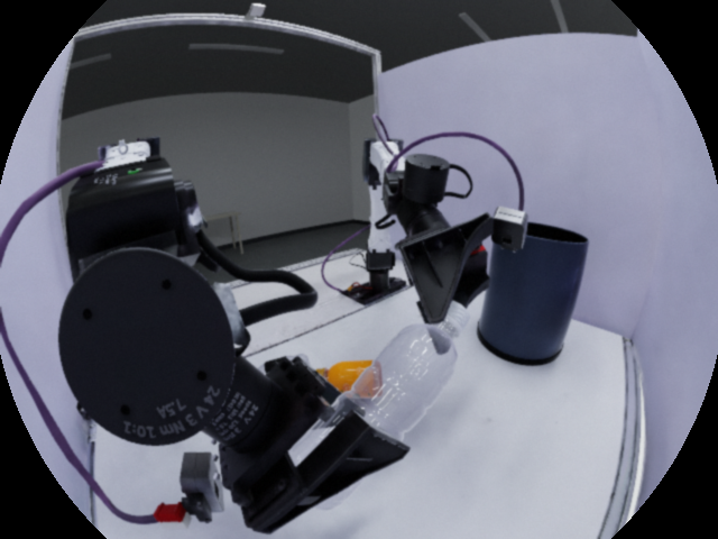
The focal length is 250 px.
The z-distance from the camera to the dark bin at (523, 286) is 40.3 cm.
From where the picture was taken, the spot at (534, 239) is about 36.9 cm away.
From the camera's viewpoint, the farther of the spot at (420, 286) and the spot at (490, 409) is the spot at (490, 409).
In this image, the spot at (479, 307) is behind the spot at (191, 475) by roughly 57.2 cm.
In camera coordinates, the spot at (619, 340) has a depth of 40.8 cm.
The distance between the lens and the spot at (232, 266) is 13.3 cm.
